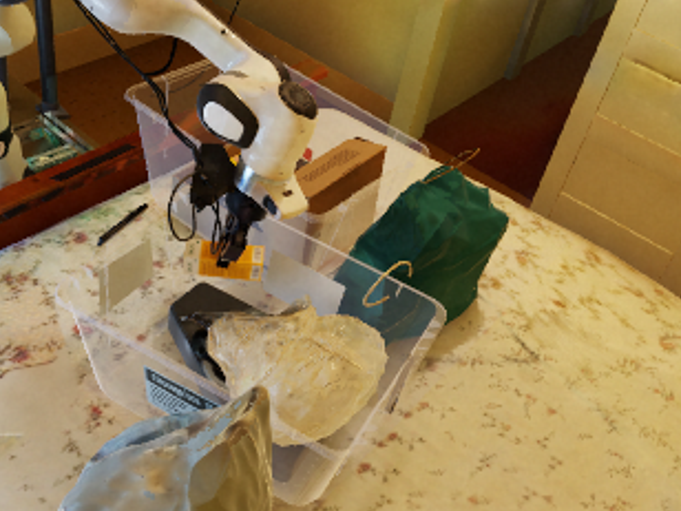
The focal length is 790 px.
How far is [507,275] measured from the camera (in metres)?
1.784

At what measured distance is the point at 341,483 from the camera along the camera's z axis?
133.0 cm

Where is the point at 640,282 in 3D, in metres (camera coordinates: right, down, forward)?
(0.710, 0.063, 1.849)

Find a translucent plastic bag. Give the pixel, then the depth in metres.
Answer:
[346,381], 1.209 metres

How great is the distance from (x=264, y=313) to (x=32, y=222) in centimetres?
57.2

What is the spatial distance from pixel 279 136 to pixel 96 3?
329mm

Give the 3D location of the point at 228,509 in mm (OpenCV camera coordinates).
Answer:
(-124, 285, 884)

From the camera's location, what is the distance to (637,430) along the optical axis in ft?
4.966

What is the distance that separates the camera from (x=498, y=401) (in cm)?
151.6

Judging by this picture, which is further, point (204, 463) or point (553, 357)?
point (553, 357)

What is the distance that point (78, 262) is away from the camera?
5.221 ft

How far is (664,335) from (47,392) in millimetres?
1278

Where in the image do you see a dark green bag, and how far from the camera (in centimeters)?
[461,228], 145.1 centimeters

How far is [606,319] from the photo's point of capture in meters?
1.737

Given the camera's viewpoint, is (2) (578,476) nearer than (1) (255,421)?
No

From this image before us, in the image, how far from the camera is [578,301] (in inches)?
69.37

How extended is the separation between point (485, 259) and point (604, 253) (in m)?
0.472

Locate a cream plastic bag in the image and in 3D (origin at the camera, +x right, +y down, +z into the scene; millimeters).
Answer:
(228, 337), at (-188, 139, 1339)

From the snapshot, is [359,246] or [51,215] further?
[51,215]

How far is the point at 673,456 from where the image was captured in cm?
148.5
